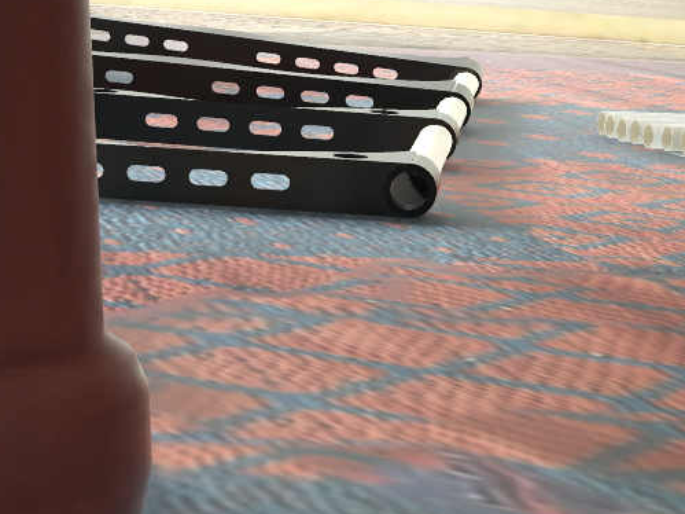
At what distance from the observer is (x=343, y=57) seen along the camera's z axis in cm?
154.5

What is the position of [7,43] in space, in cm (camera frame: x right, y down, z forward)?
(-5.5, -3.5, 44.7)

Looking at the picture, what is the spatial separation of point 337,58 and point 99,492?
110.1cm

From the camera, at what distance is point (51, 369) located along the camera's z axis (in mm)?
452

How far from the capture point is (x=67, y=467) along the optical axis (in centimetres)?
44.9

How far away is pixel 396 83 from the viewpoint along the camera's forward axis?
135.3 cm

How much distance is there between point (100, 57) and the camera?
1.355m

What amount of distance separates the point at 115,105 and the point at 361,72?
0.398 metres

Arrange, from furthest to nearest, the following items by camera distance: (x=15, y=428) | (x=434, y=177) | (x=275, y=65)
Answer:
(x=275, y=65) > (x=434, y=177) > (x=15, y=428)

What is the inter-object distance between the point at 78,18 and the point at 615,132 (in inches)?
36.09

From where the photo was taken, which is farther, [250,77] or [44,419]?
[250,77]

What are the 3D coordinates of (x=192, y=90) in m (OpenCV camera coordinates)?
(-0.074, -0.082, 1.354)

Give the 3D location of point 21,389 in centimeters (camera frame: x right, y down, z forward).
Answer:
(-5.2, 2.1, 44.4)

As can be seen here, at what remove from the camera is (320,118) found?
115.8 centimetres

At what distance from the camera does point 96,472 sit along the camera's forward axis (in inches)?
17.90

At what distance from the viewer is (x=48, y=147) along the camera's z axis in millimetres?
456

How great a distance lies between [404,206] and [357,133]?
0.186 meters

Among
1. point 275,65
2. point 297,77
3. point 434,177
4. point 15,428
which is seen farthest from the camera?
point 275,65

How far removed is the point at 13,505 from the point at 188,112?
72.9 cm

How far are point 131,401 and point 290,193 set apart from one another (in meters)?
0.509

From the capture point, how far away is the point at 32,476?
44.3 cm

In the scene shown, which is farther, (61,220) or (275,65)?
(275,65)

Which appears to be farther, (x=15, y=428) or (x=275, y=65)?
(x=275, y=65)
